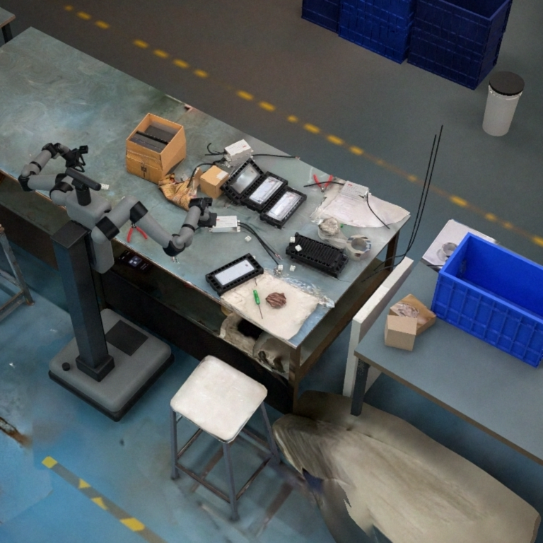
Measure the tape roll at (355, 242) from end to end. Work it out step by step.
Real size ≈ 13.1 cm
Endpoints: (357, 260), (359, 234)
Size in the image = √((359 - 357)² + (260 - 234)²) = 26 px
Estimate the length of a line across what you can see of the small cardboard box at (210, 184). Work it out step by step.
Real size ≈ 15.0 cm
Endpoints: (205, 194), (221, 169)
Size in the image = √((221 - 205)² + (194 - 169)²) = 30 px
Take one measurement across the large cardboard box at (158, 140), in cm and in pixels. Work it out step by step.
Real size ≈ 32.3 cm
Endpoints: (144, 178), (167, 120)
Size in the image = √((167 - 144)² + (178 - 120)²) = 62 px
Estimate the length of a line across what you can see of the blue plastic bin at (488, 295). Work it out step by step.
Real size ≈ 41.5 cm
Endpoints: (478, 338), (520, 256)
Size in the image = √((520 - 478)² + (338 - 256)²) = 92 px
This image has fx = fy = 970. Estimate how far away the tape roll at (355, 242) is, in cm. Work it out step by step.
Distance = focal length × real size / size in the image = 970 × 13.1 / 26 = 488.7 cm
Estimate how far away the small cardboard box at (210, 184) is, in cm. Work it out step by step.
Distance = focal length × real size / size in the image = 970 × 15.0 / 30 = 485.0 cm
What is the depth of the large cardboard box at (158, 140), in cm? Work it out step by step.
Distance = focal length × real size / size in the image = 970 × 32.3 / 62 = 505.3 cm
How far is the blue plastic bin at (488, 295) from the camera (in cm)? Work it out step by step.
Distance = focal length × real size / size in the image = 970 × 41.5 / 92 = 437.6 cm
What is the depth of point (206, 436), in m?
5.01
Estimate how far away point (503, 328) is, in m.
4.27
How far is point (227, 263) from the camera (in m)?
4.66
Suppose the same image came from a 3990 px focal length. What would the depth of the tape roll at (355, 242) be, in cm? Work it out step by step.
Distance = focal length × real size / size in the image = 3990 × 13.1 / 26 = 2010.3 cm
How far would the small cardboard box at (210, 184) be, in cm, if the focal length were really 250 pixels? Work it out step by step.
Distance = focal length × real size / size in the image = 250 × 15.0 / 30 = 125.0 cm
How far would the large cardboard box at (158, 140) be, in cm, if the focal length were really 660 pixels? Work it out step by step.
Distance = focal length × real size / size in the image = 660 × 32.3 / 62 = 343.8 cm
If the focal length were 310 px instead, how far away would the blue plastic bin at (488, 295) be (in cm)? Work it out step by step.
Distance = focal length × real size / size in the image = 310 × 41.5 / 92 = 139.8 cm
